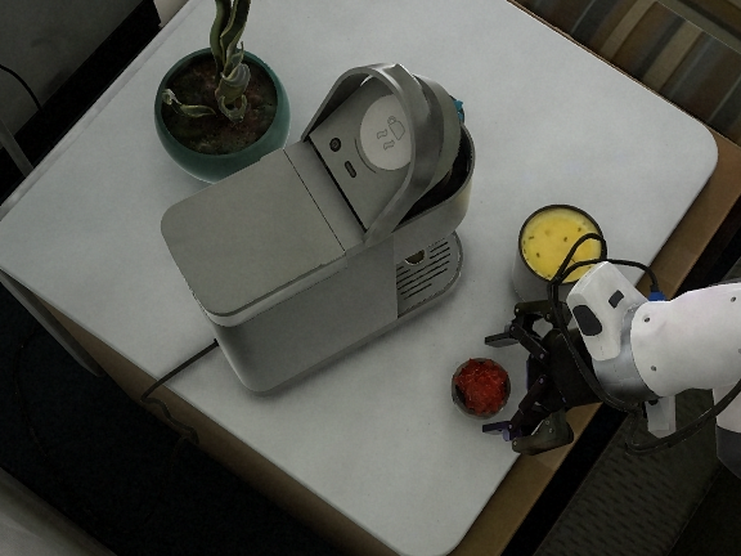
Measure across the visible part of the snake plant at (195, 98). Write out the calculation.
Actual size ≈ 13.0 cm
Edges: (154, 115), (271, 69)
Apparent size = √((271 − 154)² + (115 − 69)²) = 126 px
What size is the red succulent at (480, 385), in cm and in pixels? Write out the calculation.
Actual size ≈ 6.4 cm
Edges: (480, 357), (480, 420)
Apparent size = 420 − 357 = 63 px
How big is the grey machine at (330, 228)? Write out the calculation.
Actual size ≈ 26.7 cm
Edges: (208, 323), (465, 126)
Apparent size = √((465 − 208)² + (323 − 126)²) = 324 px
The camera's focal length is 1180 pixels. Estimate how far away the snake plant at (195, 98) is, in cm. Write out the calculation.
Depth = focal length × actual size ÷ apparent size = 1180 × 13.0 ÷ 126 = 121.7 cm
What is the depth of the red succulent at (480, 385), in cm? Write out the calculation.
Depth = focal length × actual size ÷ apparent size = 1180 × 6.4 ÷ 63 = 119.9 cm
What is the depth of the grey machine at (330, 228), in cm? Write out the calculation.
Depth = focal length × actual size ÷ apparent size = 1180 × 26.7 ÷ 324 = 97.2 cm
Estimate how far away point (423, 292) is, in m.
1.251
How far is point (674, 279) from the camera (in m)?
1.351
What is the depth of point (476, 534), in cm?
124.1
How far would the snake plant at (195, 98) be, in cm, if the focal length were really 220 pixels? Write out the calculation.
Depth = focal length × actual size ÷ apparent size = 220 × 13.0 ÷ 126 = 22.7 cm
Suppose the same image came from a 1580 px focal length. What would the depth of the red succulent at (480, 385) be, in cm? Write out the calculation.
Depth = focal length × actual size ÷ apparent size = 1580 × 6.4 ÷ 63 = 160.5 cm
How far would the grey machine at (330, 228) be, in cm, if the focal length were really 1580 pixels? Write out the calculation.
Depth = focal length × actual size ÷ apparent size = 1580 × 26.7 ÷ 324 = 130.2 cm
